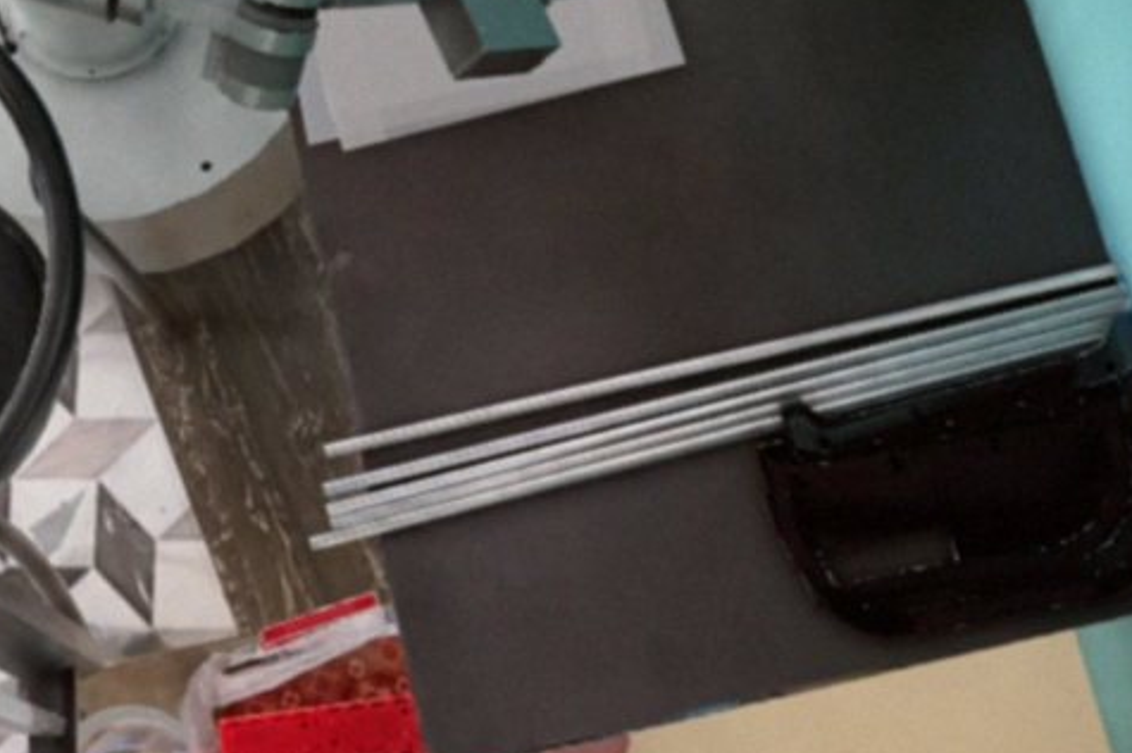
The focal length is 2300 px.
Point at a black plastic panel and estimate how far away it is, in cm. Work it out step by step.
Location: (1016, 484)
Opposite edges: (955, 436), (990, 619)
Apparent size = √((990 - 955)² + (619 - 436)²) = 186 px
Real size ≈ 14.1 cm
Depth = focal length × real size / apparent size = 2300 × 14.1 / 186 = 174.4 cm
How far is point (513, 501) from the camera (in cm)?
181.1
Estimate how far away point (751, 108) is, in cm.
189.6
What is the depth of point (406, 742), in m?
2.166
